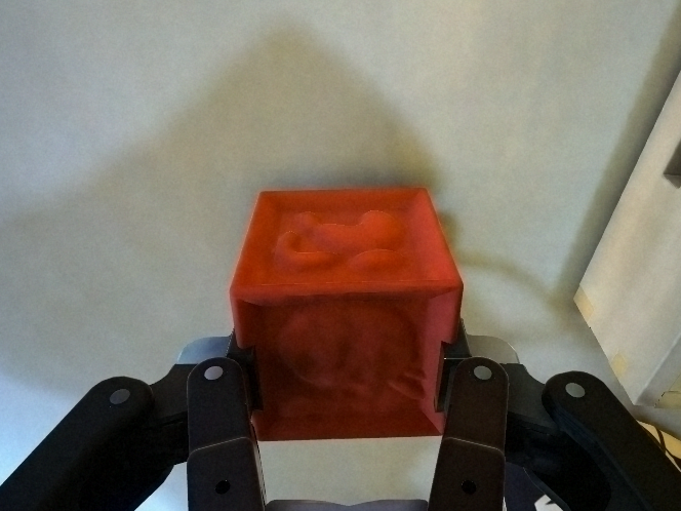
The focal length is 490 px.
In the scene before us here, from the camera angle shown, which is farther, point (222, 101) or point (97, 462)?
point (222, 101)

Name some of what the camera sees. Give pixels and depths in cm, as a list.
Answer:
- red block (385, 276): 12.1 cm

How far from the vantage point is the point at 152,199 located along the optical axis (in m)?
0.182

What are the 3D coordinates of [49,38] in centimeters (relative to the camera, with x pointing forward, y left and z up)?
(15.0, 8.7, 6.5)

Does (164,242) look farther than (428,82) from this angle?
Yes

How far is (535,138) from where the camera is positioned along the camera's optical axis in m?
0.163

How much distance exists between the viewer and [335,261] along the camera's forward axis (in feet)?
0.413

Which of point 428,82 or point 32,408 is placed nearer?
point 428,82

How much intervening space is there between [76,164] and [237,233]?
60mm

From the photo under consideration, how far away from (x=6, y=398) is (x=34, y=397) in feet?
0.047

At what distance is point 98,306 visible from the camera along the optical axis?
213 mm

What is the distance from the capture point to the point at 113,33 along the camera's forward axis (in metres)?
0.149

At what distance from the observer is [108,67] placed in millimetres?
155

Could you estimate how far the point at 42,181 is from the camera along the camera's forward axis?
0.586 feet

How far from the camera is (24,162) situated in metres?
0.175

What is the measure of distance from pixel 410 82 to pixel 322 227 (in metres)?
0.056

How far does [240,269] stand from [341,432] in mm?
56

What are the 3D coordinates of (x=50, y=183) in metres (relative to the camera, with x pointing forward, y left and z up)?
(0.179, 0.104, 0.026)
